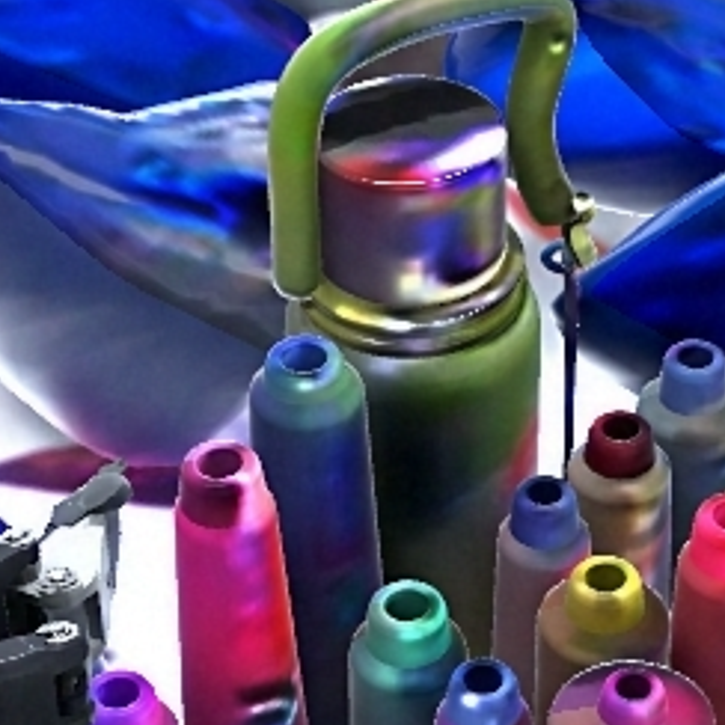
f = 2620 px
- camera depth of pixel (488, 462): 36 in
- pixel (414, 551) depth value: 37 in
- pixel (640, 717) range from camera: 33 in
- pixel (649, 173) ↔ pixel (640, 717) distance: 11 in
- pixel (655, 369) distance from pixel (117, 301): 8 in
